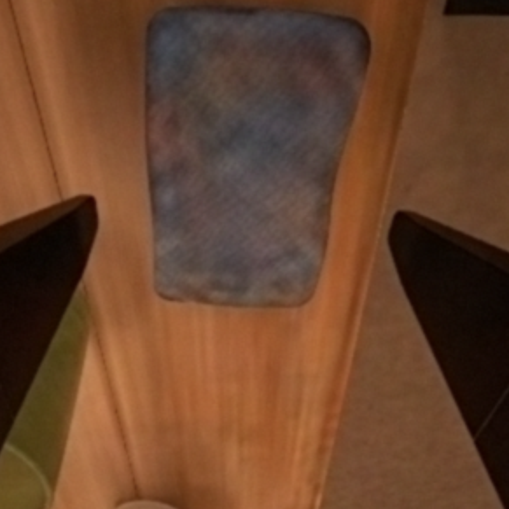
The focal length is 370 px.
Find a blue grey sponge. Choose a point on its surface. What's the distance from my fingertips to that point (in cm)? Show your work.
Where the fingertips would meet: at (244, 219), depth ≈ 11.0 cm
Blue grey sponge: at (214, 151), depth ≈ 12.3 cm
Forward = object depth − fingertip depth = 12.3 − 11.0 = 1.3 cm
Right of the fingertips ≈ -0.9 cm
Down from the fingertips ≈ -2.3 cm
Total distance = √(forward² + right² + down²) = √(1.3² + (-0.9)² + (-2.3)²) = 2.8 cm
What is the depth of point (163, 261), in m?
0.15
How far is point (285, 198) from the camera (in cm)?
13.1
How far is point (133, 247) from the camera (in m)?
0.17
